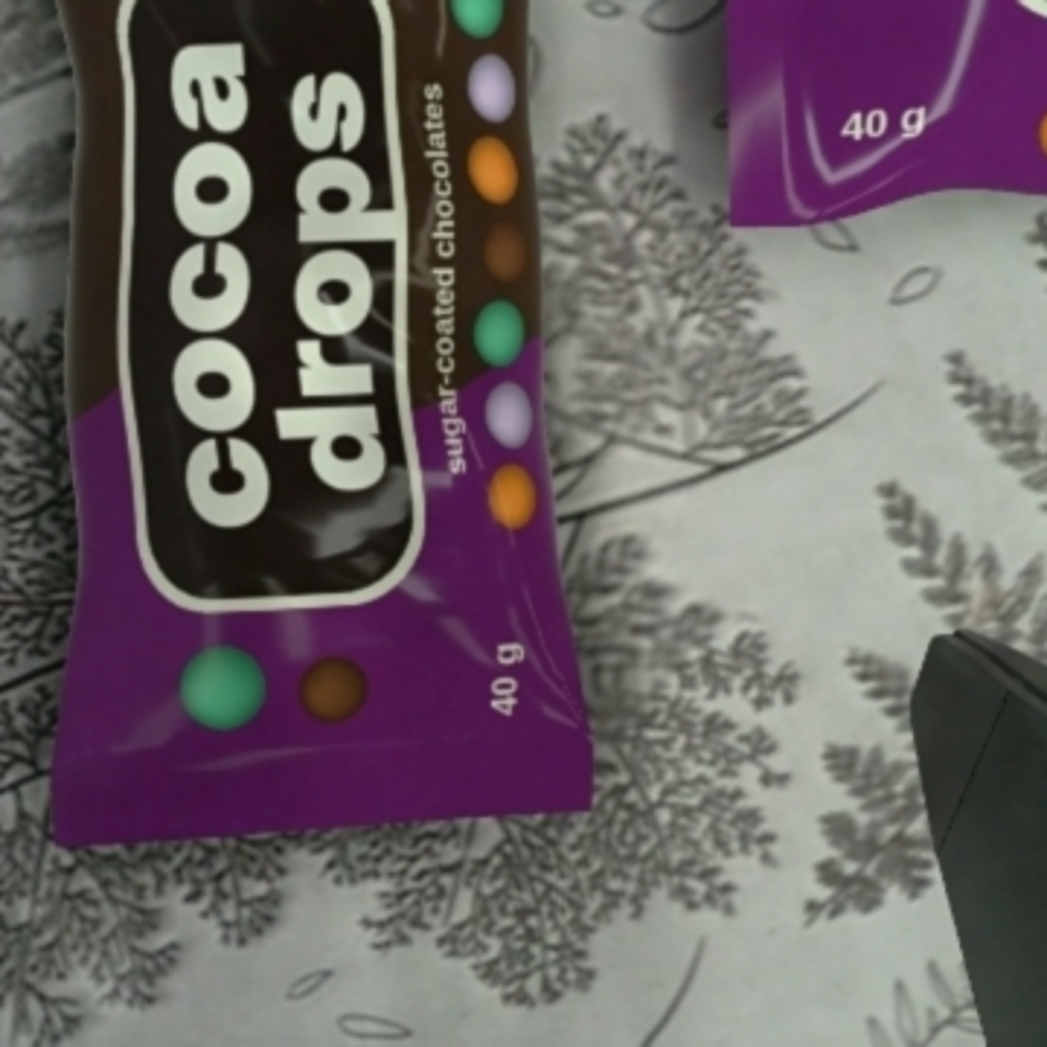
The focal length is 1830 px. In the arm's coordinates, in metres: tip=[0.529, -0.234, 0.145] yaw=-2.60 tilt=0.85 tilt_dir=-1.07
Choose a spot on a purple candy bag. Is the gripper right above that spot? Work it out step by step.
Purple candy bag: at (391, 443)
Spot straight below the gripper: (432, 572)
Error right in the picture ≈ -0.004 m
Error up in the picture ≈ 0.014 m
Picture right, in the arm's axes = (cos(yaw), sin(yaw)) = (cos(-2.60), sin(-2.60)) = (-0.857, -0.516)
Picture up, in the arm's axes = (-sin(yaw), cos(yaw)) = (0.516, -0.857)
Move = error right × picture right + error up × picture up = -0.004 × (-0.857, -0.516) + 0.014 × (0.516, -0.857) = (0.011, -0.010) m
Goal = tip + move = (0.529, -0.234) + (0.011, -0.010) = (0.540, -0.244) m
Length of the move = √(0.011² + (-0.010)²) = 0.015 m
Lined up (within 0.02 m)? 0.015 < 0.02, so yes
